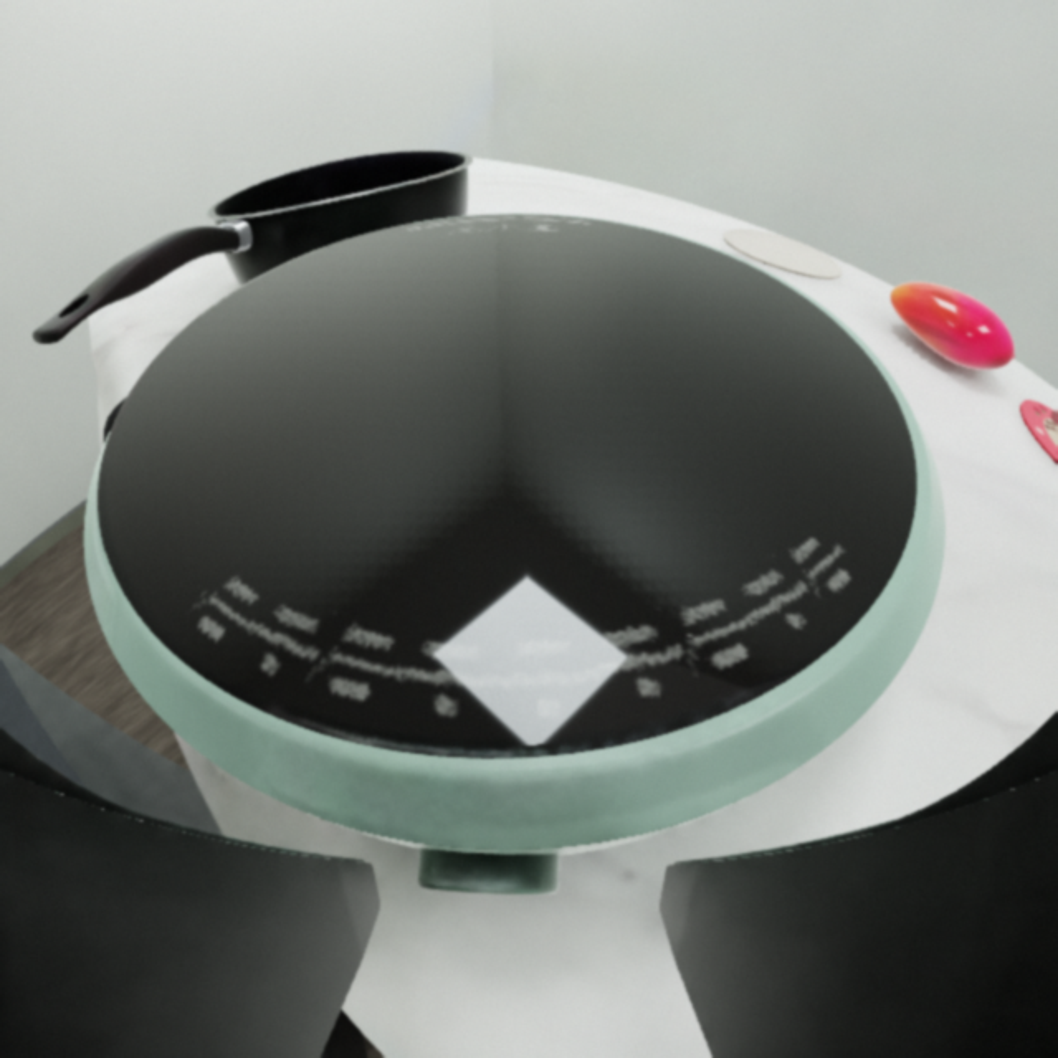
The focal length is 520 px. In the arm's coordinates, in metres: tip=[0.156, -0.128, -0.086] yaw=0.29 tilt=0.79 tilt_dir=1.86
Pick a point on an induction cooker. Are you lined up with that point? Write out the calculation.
Induction cooker: pixel (462, 503)
Where the gripper would land if lowered vertically: (519, 892)
Offset right in the picture: about -0.011 m
Offset up in the picture: about 0.065 m
Picture right, in the arm's axes = (cos(yaw), sin(yaw)) = (cos(0.29), sin(0.29)) = (0.958, 0.286)
Picture up, in the arm's axes = (-sin(yaw), cos(yaw)) = (-0.286, 0.958)
Move = offset right * picture right + offset up * picture up = -0.011 * (0.958, 0.286) + 0.065 * (-0.286, 0.958) = (-0.029, 0.059) m
New position = tip + move = (0.156, -0.128) + (-0.029, 0.059) = (0.127, -0.069) m
Distance to move = sqrt((-0.029)^2 + 0.059^2) = 0.066 m
Lined up (within 0.02 m)? 0.066 >= 0.02, so no
